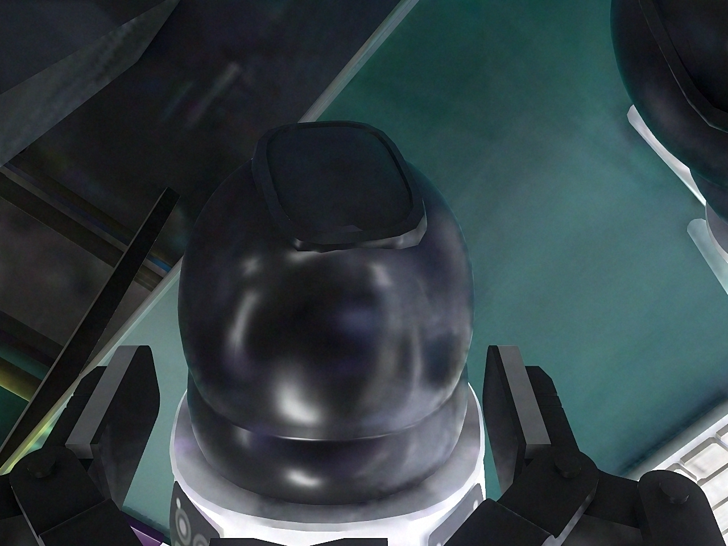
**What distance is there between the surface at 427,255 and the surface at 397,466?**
55 millimetres.

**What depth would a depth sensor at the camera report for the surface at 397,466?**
170 millimetres.

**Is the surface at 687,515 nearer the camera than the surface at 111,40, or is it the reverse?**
The surface at 687,515.

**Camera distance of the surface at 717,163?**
150 millimetres.

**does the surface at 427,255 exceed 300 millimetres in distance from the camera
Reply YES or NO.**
NO.

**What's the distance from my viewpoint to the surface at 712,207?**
178 millimetres.

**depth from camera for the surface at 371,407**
160 millimetres.

